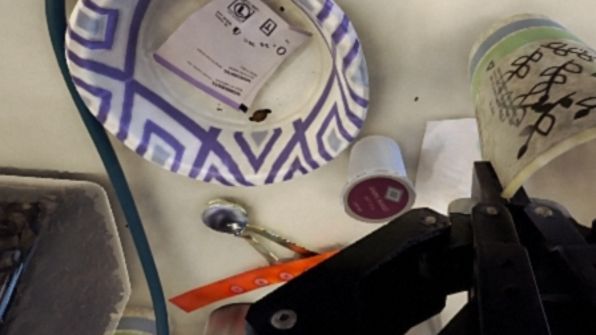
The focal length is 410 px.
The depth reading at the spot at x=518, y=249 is ninety-one millimetres.
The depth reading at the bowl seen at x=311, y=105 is two hundred seventy-seven millimetres.
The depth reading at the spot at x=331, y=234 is three hundred seventy-nine millimetres.
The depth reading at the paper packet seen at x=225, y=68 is two hundred sixty-four millimetres.
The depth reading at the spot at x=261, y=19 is two hundred thirty-five millimetres.
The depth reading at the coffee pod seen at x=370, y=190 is two hundred seventy-one millimetres.
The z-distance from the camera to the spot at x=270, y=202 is three hundred fifty-seven millimetres.
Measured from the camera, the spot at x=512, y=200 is one hundred twenty-three millimetres away.
